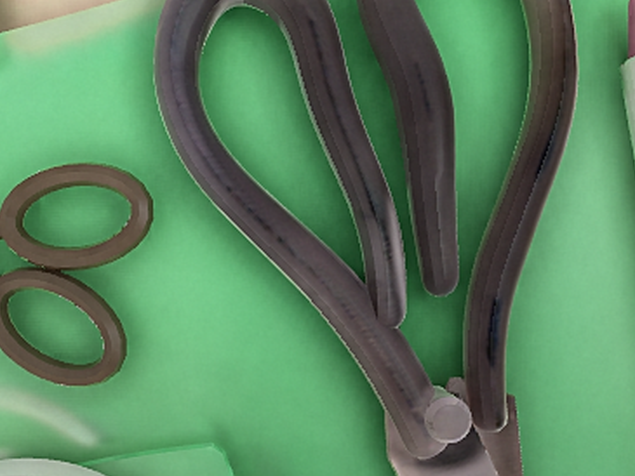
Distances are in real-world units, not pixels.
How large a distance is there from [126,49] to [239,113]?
2.9 centimetres

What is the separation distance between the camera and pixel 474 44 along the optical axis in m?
0.13

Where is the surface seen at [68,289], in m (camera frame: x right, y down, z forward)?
(-0.054, 0.011, 0.107)

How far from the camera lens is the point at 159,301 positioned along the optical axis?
0.12m

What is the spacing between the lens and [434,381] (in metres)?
0.12

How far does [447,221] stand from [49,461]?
101 millimetres

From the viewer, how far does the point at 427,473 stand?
11.4 centimetres

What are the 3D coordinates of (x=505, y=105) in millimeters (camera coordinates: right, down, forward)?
(41, -29, 126)

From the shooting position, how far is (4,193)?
0.11 m

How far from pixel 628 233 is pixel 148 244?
0.357 feet

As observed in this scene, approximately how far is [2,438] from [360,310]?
8.7cm

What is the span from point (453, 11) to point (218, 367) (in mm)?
95

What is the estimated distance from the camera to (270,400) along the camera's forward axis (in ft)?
0.39

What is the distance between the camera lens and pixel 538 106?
118mm

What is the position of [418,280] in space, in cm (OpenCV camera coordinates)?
(2.2, 1.1, 12.3)

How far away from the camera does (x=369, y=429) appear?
12.0cm

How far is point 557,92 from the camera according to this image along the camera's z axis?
0.12 metres

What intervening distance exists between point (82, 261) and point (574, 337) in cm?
11.2
